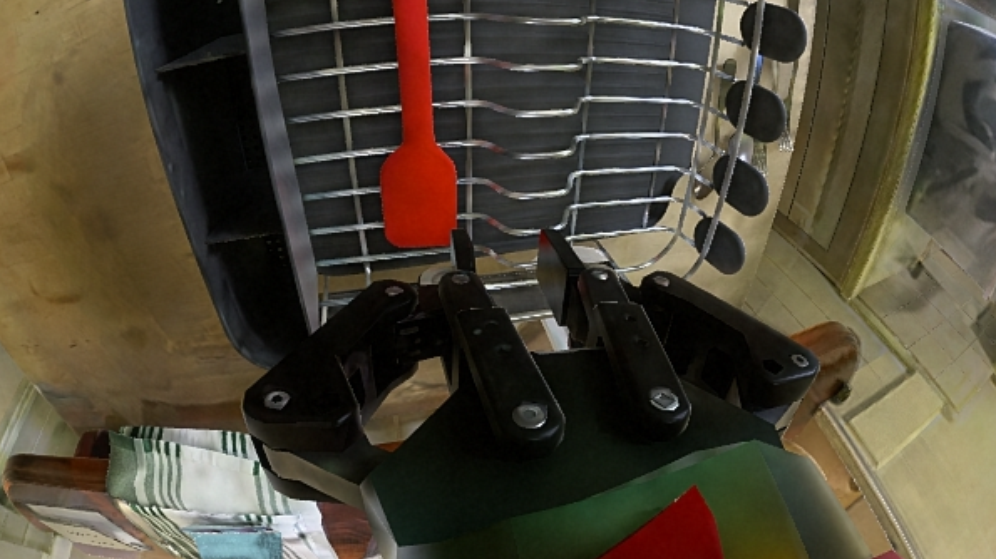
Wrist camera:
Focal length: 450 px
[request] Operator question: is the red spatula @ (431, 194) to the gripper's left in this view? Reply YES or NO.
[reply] YES
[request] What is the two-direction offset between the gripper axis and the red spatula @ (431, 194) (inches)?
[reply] 1.0 inches left, 1.2 inches down
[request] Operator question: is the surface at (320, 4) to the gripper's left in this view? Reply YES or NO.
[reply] YES
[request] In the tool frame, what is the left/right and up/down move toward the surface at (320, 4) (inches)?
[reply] 3.9 inches left, 4.3 inches up
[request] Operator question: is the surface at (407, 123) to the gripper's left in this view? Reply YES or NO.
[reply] YES
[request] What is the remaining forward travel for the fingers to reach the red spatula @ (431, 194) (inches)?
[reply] 6.3 inches
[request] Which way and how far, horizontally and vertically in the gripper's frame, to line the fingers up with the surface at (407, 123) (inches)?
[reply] 1.6 inches left, 1.0 inches up
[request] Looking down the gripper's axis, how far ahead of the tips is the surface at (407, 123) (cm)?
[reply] 15.2 centimeters
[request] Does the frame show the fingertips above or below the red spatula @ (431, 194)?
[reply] below
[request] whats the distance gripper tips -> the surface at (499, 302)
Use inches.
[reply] 7.3 inches
